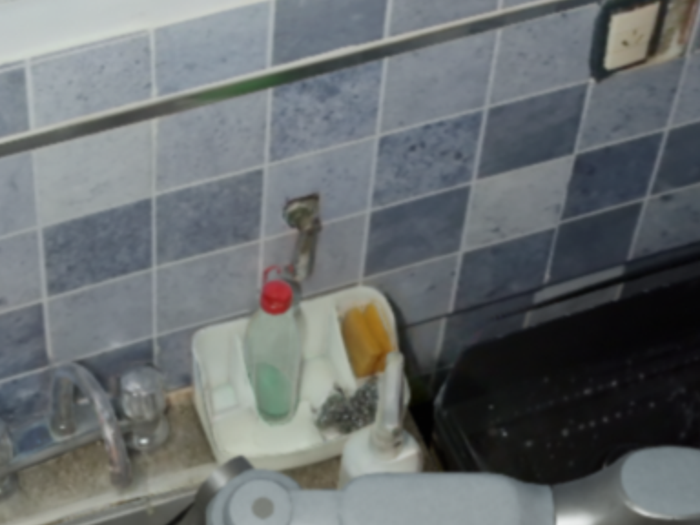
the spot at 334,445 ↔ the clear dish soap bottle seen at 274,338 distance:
15 cm
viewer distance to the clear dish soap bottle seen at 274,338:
217 cm
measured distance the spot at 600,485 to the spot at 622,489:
2 cm
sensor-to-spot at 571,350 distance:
236 cm
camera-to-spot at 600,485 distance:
186 cm
